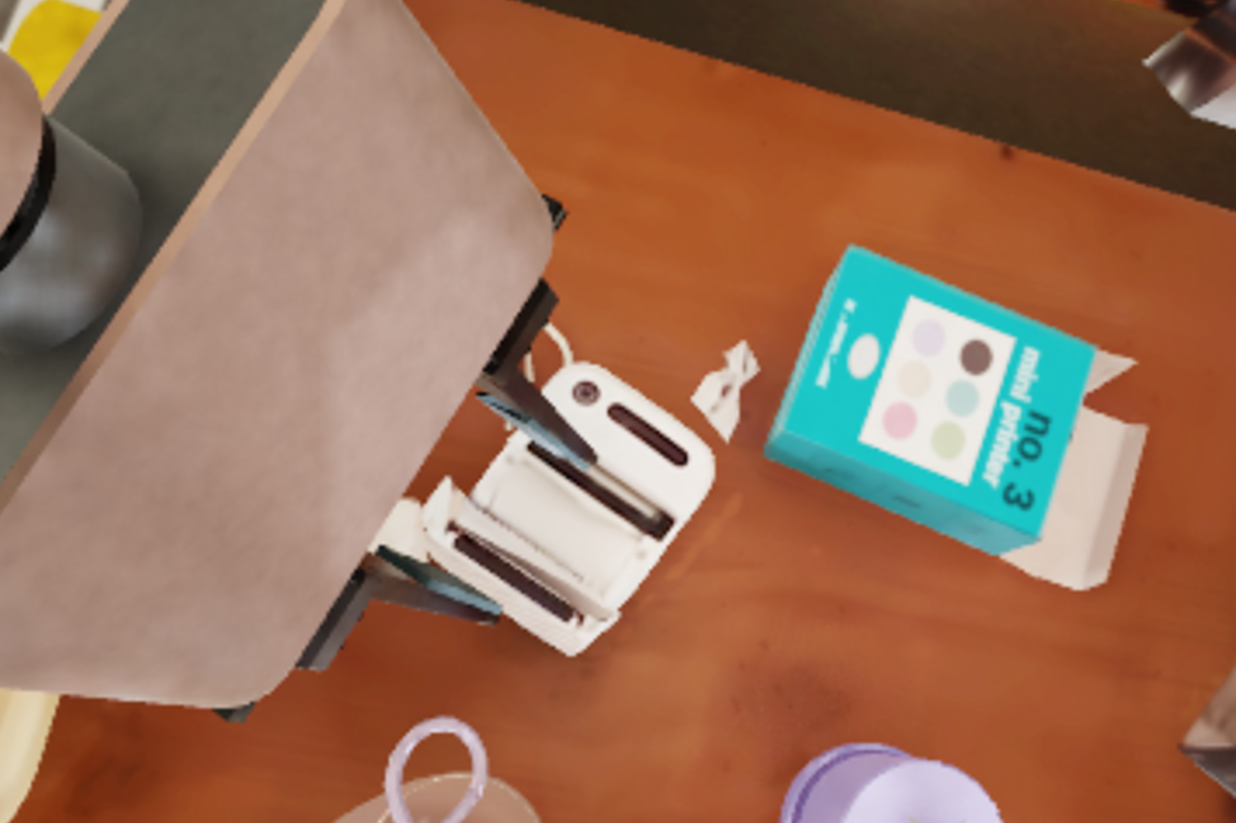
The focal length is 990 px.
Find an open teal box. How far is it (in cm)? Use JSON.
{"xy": [1046, 494], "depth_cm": 43.8}
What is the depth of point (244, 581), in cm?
19.9
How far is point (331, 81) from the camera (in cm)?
16.3
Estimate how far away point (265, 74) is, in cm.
15.9
